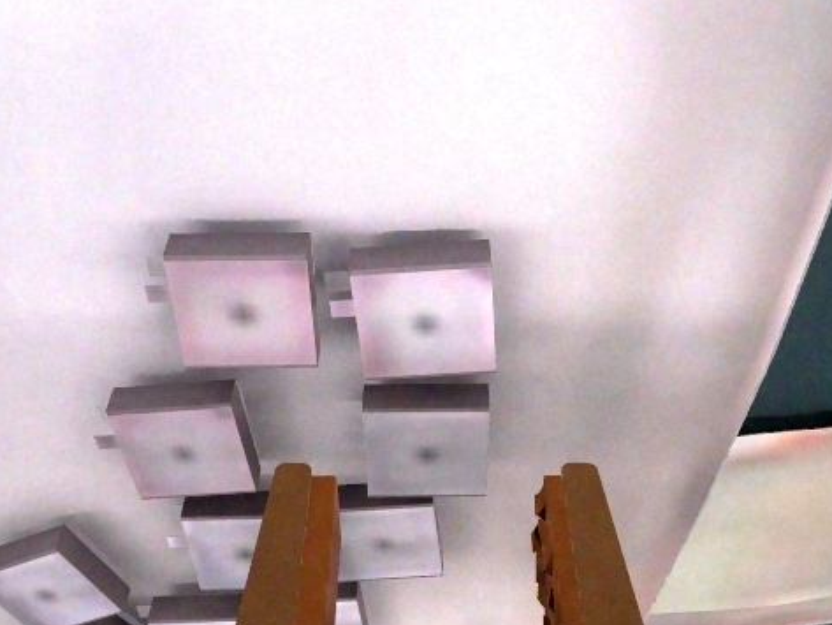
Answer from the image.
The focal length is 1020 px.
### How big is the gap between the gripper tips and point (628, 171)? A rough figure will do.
~5cm

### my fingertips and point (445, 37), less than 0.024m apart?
no

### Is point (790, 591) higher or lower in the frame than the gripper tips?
lower

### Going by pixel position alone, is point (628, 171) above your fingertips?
yes

